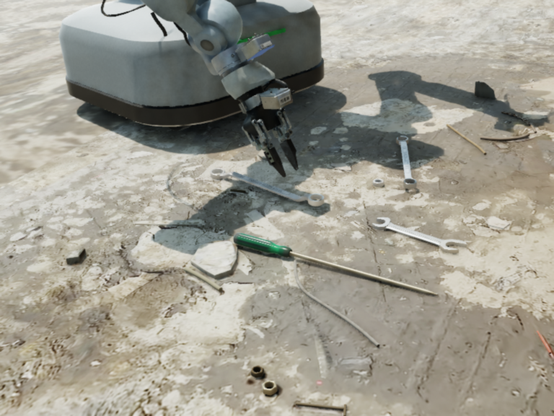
[request] Please report the distance between the lens and the spot at (144, 15). In feet, please. Round it.
[reply] I'd estimate 5 feet.
[request] I want to know how far the spot at (296, 390) is from the camera. In feet, please. Round it.
[reply] I'd say 3 feet.
[request] Camera-to-silver ring wrench near (294, 197) range? In feet, please. Round it.
[reply] It's roughly 4 feet from the lens.
[request] Estimate the camera's range to the green handled screwdriver near (244, 243). In feet, please. Round it.
[reply] Looks like 4 feet.
[request] Estimate depth: the silver open end wrench near (429, 239). In feet, please. Round it.
[reply] It's 4 feet away.
[request] Can you tell me whether the spot at (546, 66) or the spot at (148, 227) is closer to the camera?
[reply] The closer one is the spot at (148, 227).
[request] the spot at (454, 265) vs the spot at (74, 46), which is further away
[reply] The spot at (74, 46) is the farther one.
